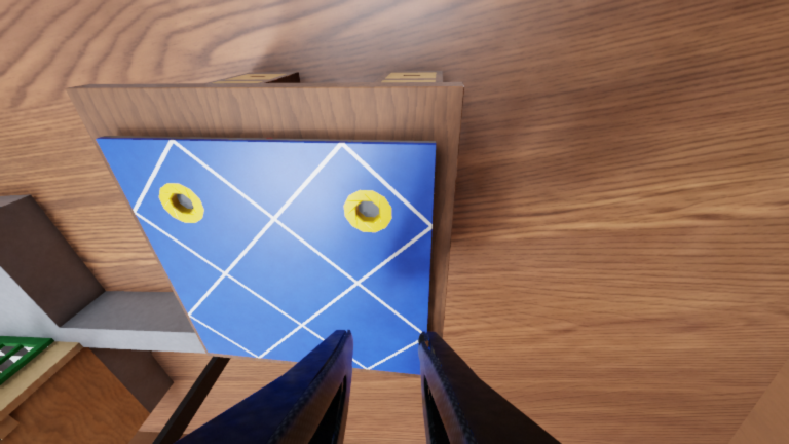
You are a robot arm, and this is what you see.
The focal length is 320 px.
* **jaws-to-panel translation:** Left: 0.043 metres, then up: 0.017 metres, then forward: 0.035 metres.
* **hand lateral shift for point (239, 121):** Left: 0.052 metres.
* **Up/down (gripper camera) from the tool axis to point (474, 103):** Up.
